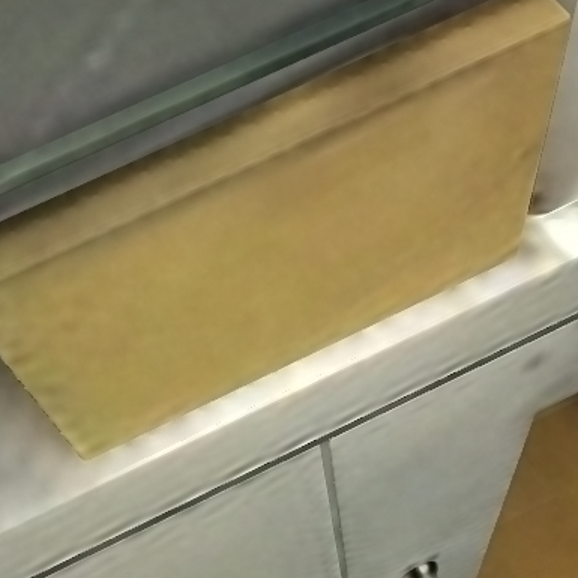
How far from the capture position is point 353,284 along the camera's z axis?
1.032 ft

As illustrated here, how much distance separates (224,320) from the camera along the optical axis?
0.294 m

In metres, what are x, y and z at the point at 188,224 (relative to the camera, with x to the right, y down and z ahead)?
(-0.027, -0.017, 0.247)

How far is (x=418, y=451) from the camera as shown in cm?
45.5

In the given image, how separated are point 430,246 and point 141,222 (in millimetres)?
119

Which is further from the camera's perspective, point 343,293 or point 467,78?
point 343,293

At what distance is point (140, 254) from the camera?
0.810 feet

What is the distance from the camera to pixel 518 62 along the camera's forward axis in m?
0.259

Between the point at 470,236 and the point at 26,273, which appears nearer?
the point at 26,273

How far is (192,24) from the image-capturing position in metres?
0.211

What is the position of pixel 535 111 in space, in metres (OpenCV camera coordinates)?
(0.074, -0.053, 0.282)

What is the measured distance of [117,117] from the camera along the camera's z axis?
8.66 inches

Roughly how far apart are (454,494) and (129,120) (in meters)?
0.393

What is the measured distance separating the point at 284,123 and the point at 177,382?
0.108 metres

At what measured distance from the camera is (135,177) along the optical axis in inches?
9.45

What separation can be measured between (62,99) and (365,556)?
1.417 feet

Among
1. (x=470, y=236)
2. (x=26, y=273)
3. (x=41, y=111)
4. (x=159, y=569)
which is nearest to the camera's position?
(x=41, y=111)
